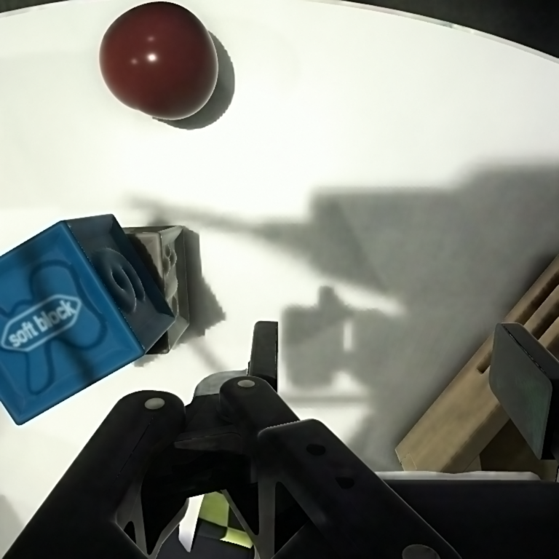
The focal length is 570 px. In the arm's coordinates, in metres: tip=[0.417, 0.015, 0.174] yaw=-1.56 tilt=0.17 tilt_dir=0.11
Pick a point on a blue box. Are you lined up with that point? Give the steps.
Blue box: pixel (47, 341)
Spot straight below the gripper: (343, 280)
Offset right in the picture ~ -0.112 m
Offset up in the picture ~ -0.005 m
Picture right, in the arm's axes = (cos(yaw), sin(yaw)) = (cos(-1.56), sin(-1.56)) = (0.011, -1.000)
Picture up, in the arm's axes = (-sin(yaw), cos(yaw)) = (1.000, 0.011)
Move = offset right * picture right + offset up * picture up = -0.112 * (0.011, -1.000) + (-0.005) * (1.000, 0.011) = (-0.006, 0.112) m
Goal = tip + move = (0.417, 0.015) + (-0.006, 0.112) = (0.411, 0.127) m
Distance to move = sqrt((-0.006)**2 + 0.112**2) = 0.112 m
Lined up (within 0.02 m)? 0.112 >= 0.02, so no
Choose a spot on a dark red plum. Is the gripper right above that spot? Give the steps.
Dark red plum: pixel (153, 78)
Spot straight below the gripper: (343, 280)
Offset right in the picture ~ -0.084 m
Offset up in the picture ~ 0.093 m
Picture right, in the arm's axes = (cos(yaw), sin(yaw)) = (cos(-1.56), sin(-1.56)) = (0.011, -1.000)
Picture up, in the arm's axes = (-sin(yaw), cos(yaw)) = (1.000, 0.011)
Move = offset right * picture right + offset up * picture up = -0.084 * (0.011, -1.000) + 0.093 * (1.000, 0.011) = (0.092, 0.085) m
Goal = tip + move = (0.417, 0.015) + (0.092, 0.085) = (0.509, 0.100) m
Distance to move = sqrt(0.092**2 + 0.085**2) = 0.125 m
Lined up (within 0.02 m)? 0.125 >= 0.02, so no
